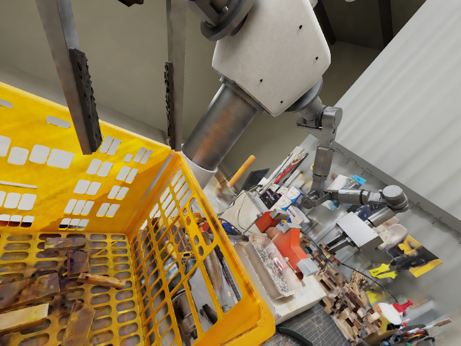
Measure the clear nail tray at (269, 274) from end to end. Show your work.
True size: about 16.5 cm
Edge pixels: (257, 235), (288, 296)
Size in pixels = sqrt((288 - 257)^2 + (296 - 235)^2) = 68 px
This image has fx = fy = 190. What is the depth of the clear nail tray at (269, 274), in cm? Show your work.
Distance = focal length * true size / size in pixels = 190 * 16.5 / 68 = 46.1 cm
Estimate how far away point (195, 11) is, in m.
0.434
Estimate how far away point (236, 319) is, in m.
0.203
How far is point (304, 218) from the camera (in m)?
1.173
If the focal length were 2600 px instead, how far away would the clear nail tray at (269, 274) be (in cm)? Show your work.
Distance = focal length * true size / size in pixels = 2600 * 16.5 / 68 = 630.9 cm
